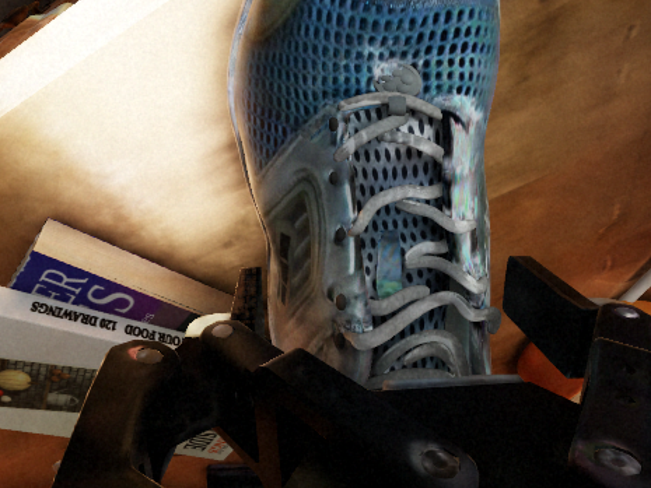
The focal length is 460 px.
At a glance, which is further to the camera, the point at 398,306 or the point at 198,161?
the point at 198,161

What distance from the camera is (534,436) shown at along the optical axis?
8.5cm

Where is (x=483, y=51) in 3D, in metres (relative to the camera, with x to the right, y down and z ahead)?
(0.050, -0.062, 0.146)

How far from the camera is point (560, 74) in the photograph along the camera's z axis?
0.218m

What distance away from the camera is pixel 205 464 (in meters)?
0.451

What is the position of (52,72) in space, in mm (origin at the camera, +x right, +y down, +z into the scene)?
(-116, -73, 181)

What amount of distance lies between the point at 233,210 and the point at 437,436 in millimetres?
188

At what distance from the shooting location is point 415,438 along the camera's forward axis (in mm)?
75

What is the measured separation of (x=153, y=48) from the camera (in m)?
0.179

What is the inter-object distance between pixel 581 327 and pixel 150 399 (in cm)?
10.9

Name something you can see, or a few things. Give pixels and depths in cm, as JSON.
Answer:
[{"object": "purple book", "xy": [67, 276], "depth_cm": 21.9}]

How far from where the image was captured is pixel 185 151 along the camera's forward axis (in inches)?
8.44

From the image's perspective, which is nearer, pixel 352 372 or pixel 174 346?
pixel 352 372

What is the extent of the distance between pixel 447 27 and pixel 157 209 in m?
0.167

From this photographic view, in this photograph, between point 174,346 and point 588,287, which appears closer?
point 174,346

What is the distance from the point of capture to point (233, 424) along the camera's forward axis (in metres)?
0.114

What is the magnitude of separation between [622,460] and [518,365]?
1.090 feet

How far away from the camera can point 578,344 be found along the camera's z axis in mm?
129
